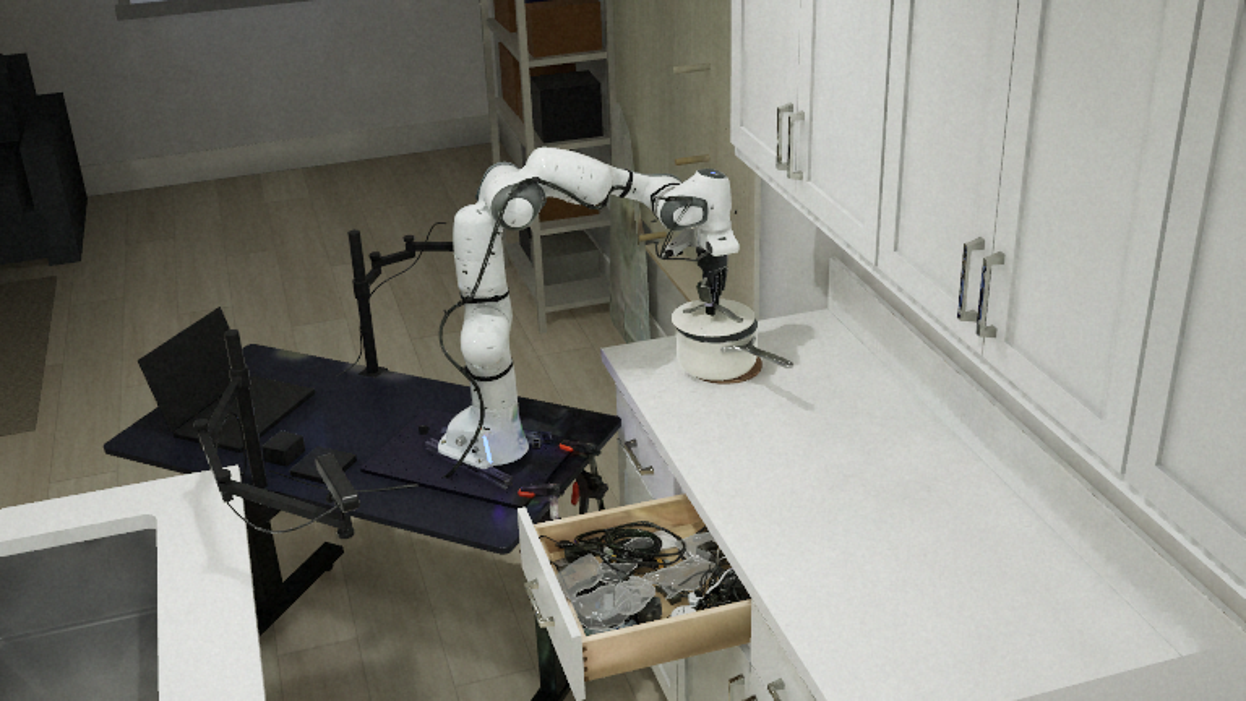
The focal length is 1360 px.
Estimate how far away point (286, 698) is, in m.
3.751
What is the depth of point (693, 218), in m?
3.098
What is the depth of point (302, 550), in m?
4.354
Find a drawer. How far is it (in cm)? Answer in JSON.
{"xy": [700, 628], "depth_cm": 271.6}
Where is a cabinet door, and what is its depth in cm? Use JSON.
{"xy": [1060, 140], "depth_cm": 197.8}
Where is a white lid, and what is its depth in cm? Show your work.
Location: (740, 320)
Edges: (672, 320), (754, 315)
Span in the image = √((754 − 672)² + (320 − 315)²) = 82 px
Physical span ≈ 19.9 cm
Distance from the camera = focal length × physical span / span in the image = 1360 × 19.9 / 82 = 330.0 cm
